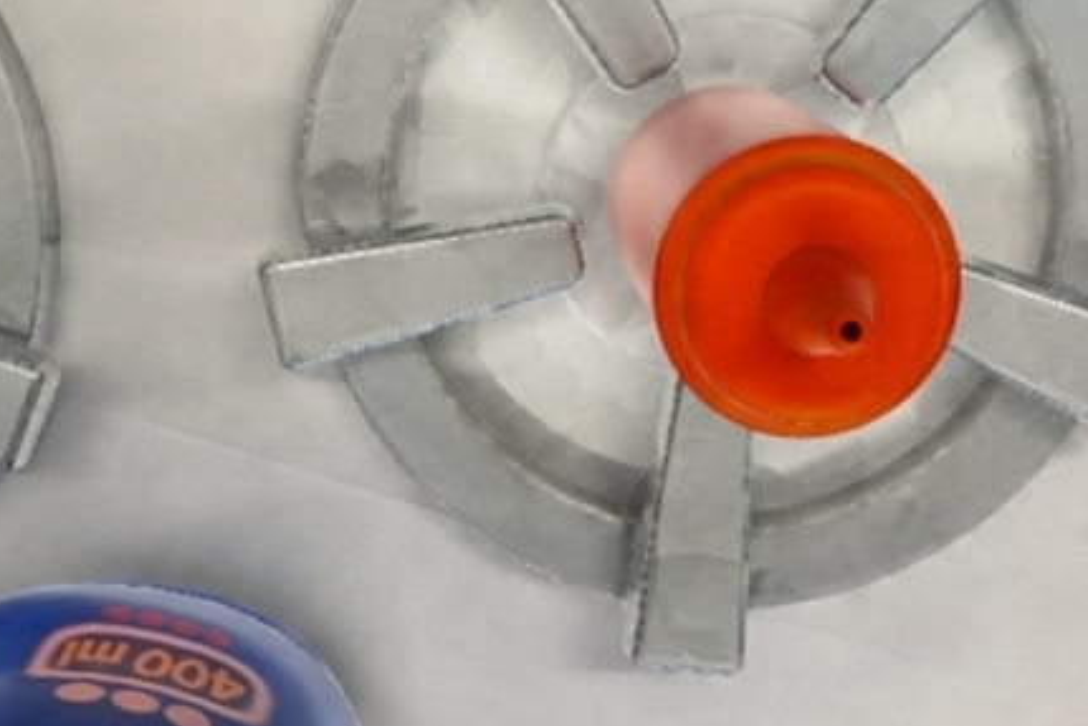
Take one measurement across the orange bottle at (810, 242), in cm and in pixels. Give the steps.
Physical span ≈ 3.4 cm
Edge pixels: (652, 316), (928, 188)
Span in pixels = √((928 - 652)² + (316 - 188)²) = 304 px
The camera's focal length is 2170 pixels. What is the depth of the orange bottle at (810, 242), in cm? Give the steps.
Depth = focal length · physical span / span in pixels = 2170 · 3.4 / 304 = 24.3 cm
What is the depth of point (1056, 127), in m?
0.333
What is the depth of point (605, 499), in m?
0.347
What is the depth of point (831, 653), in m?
0.354
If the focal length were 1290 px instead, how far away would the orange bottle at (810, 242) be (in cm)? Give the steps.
Depth = focal length · physical span / span in pixels = 1290 · 3.4 / 304 = 14.4 cm
